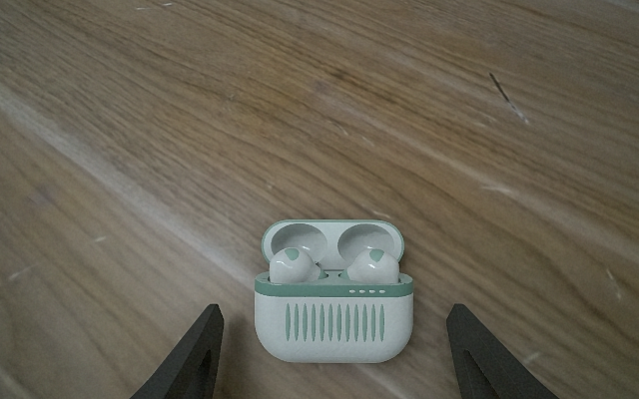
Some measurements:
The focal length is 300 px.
checking depth order, the surface at column 606, row 16 or the surface at column 179, row 270 nearer the camera?
surface at column 179, row 270
What is the Euclidean distance between the surface at column 606, row 16 and the surface at column 179, row 270 in mm? Digits only.
302
Which of these two is further from the camera: the surface at column 203, row 1, the surface at column 207, row 294?
surface at column 203, row 1
Find which of the surface at column 298, row 149 and the surface at column 364, row 220 lies farther from the camera.
surface at column 298, row 149
Could you tell me how far apart the surface at column 364, row 220 and the surface at column 298, row 149 really are in mm? Digits only.
58
How far is the surface at column 584, row 293 from me, looking through this camera in mm? Digits only.
132
